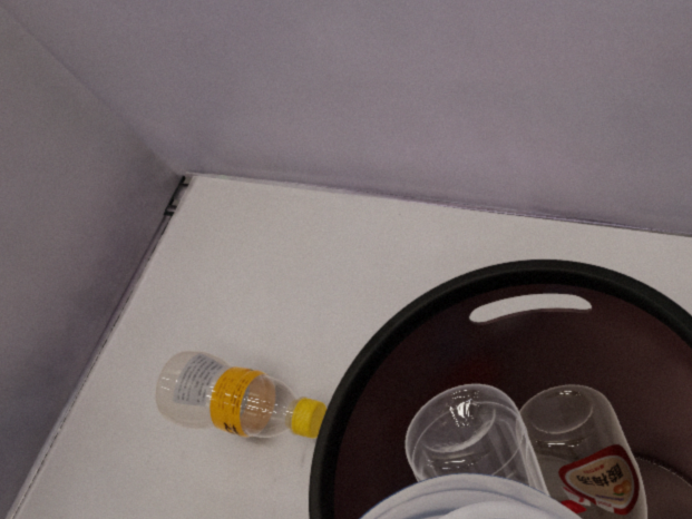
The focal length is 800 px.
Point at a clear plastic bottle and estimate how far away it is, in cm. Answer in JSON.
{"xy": [218, 388], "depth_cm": 66.8}
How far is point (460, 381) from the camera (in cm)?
45.7
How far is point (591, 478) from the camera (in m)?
0.447
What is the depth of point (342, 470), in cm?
39.3
